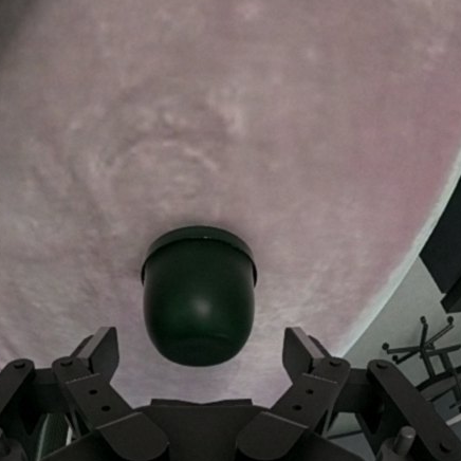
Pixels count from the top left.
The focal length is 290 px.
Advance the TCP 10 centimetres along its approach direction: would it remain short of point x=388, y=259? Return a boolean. false
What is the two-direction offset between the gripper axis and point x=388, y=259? 15.7 centimetres to the right, 3.1 centimetres up
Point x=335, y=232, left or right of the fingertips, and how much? 9.6 centimetres to the right
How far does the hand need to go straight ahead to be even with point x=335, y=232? 5.3 centimetres
